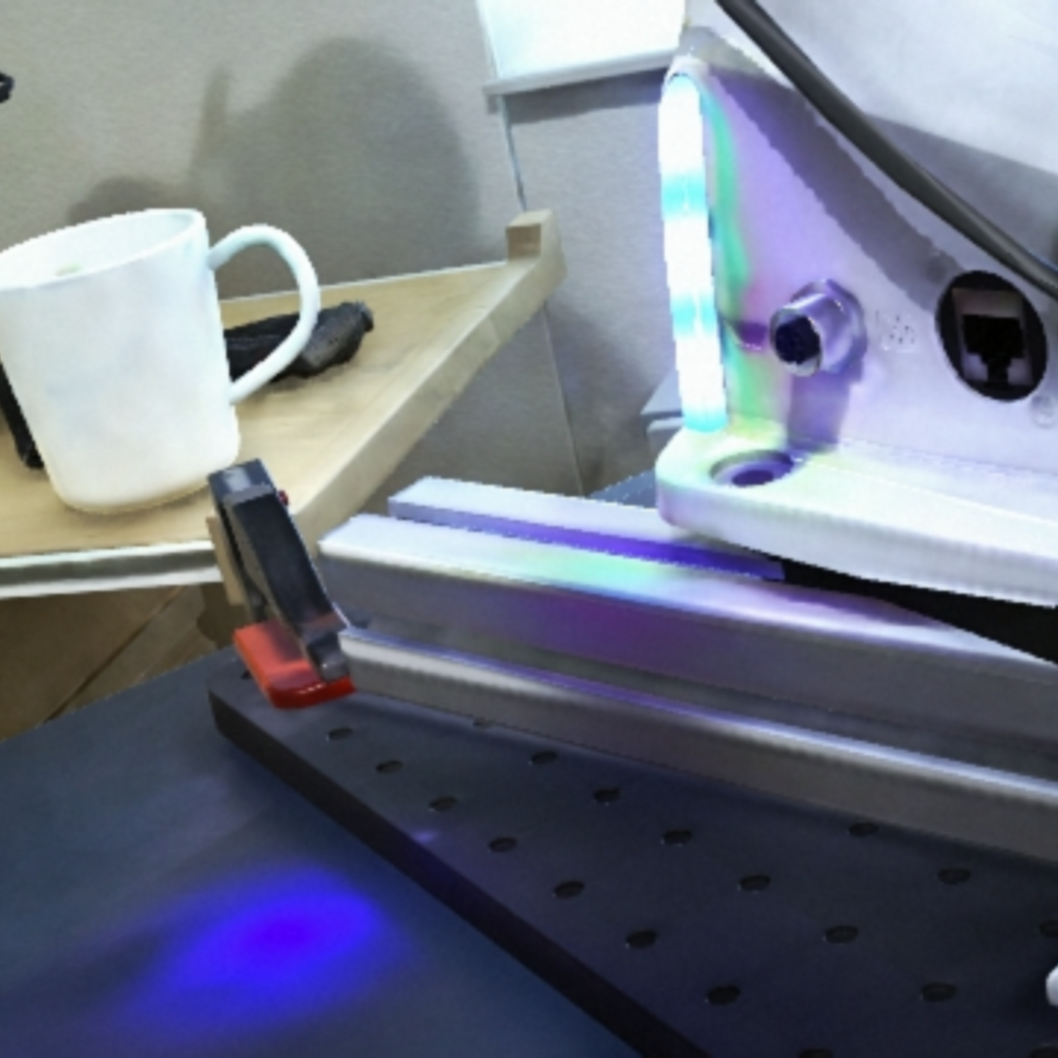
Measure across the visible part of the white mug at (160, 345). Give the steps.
Actual size ~ 12.7 cm
Opposite edges: (18, 405), (317, 279)
Size in the image = sqrt((317 - 18)**2 + (405 - 279)**2) = 324 px
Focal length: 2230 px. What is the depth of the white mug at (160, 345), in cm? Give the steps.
Distance from the camera = focal length * actual size / size in the image = 2230 * 12.7 / 324 = 87.4 cm
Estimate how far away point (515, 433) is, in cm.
129.7
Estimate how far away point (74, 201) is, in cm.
134.8
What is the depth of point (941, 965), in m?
0.375
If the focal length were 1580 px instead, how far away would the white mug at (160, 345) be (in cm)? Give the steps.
Distance from the camera = focal length * actual size / size in the image = 1580 * 12.7 / 324 = 61.9 cm
